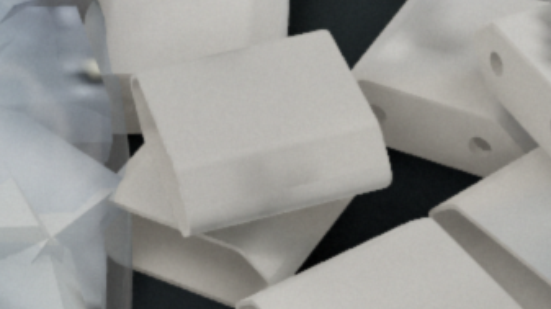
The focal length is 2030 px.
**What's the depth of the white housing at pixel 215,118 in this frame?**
301mm

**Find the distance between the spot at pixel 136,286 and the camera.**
315mm

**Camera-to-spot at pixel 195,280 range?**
314mm

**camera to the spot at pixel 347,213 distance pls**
325mm

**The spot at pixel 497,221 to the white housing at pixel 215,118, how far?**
45mm

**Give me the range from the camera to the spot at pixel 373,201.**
326mm

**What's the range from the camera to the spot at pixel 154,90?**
307mm

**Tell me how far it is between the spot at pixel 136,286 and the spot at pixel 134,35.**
48mm

